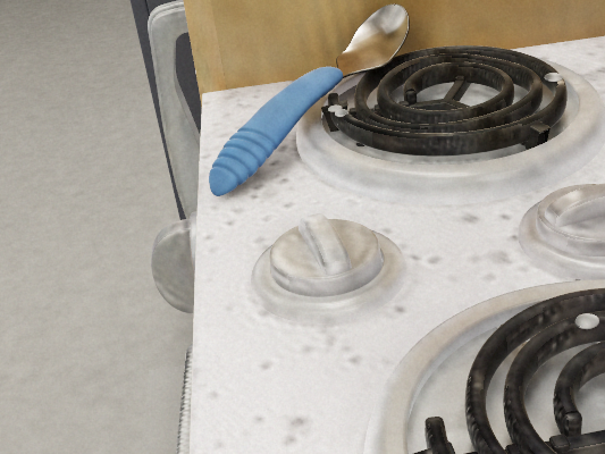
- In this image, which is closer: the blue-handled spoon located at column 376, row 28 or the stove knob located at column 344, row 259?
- The stove knob
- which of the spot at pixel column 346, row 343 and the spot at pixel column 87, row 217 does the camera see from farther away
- The spot at pixel column 87, row 217
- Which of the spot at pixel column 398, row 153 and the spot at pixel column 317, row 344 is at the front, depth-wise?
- The spot at pixel column 317, row 344
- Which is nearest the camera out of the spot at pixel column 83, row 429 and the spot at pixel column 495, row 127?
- The spot at pixel column 495, row 127
